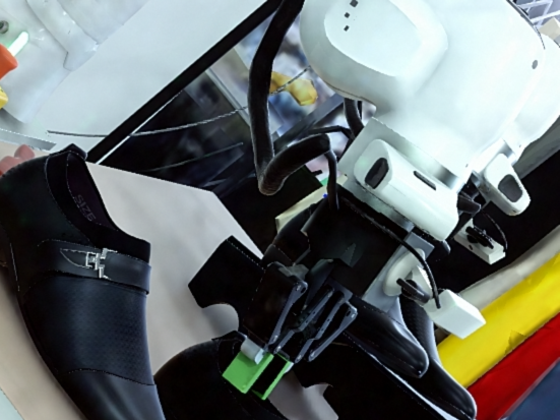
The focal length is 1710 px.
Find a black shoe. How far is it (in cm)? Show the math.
Pixel: (75, 317)
Opposite edges: (35, 347), (150, 284)
Apparent size = √((150 - 35)² + (347 - 284)²) = 131 px
Physical size ≈ 10.5 cm
Depth = focal length × physical size / apparent size = 1710 × 10.5 / 131 = 137.1 cm
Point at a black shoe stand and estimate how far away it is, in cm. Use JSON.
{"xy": [382, 392], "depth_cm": 189.0}
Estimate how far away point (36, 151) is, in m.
1.708
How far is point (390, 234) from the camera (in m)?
1.265
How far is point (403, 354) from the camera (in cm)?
166.0
